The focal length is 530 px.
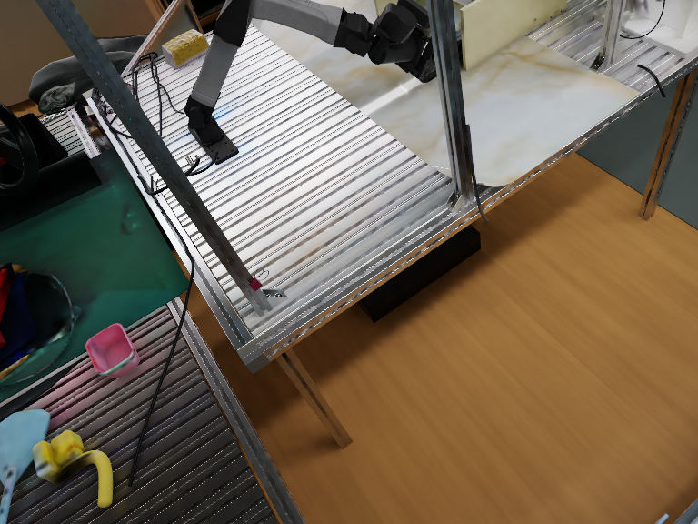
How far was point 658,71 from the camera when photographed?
4.065 ft

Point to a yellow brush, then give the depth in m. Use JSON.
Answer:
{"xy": [48, 467], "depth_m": 0.973}

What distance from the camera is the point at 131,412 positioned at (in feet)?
3.463

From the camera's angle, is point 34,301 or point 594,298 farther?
point 594,298

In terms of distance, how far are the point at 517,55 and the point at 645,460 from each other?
1.154 metres

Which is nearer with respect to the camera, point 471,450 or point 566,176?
point 471,450

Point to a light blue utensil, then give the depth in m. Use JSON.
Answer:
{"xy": [33, 422], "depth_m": 1.063}

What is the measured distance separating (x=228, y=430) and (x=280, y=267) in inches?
13.26

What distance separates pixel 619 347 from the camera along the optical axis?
160.9 cm

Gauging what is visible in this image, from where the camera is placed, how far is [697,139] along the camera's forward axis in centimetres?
202.3

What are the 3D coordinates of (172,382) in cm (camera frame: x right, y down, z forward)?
(-34.2, 23.5, 107.5)

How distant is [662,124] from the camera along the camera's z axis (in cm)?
211.2

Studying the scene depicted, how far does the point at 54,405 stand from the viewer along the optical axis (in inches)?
43.57

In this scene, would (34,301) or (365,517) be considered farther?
(365,517)

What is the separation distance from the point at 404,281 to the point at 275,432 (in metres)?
0.642

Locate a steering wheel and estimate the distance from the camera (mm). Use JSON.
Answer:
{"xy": [0, 156], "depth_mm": 1449}

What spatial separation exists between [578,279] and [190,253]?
1.274 meters

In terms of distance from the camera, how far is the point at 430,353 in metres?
1.748

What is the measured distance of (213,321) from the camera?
6.664 feet

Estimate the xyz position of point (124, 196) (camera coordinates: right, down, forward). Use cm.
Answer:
(-58.4, -17.2, 145.2)
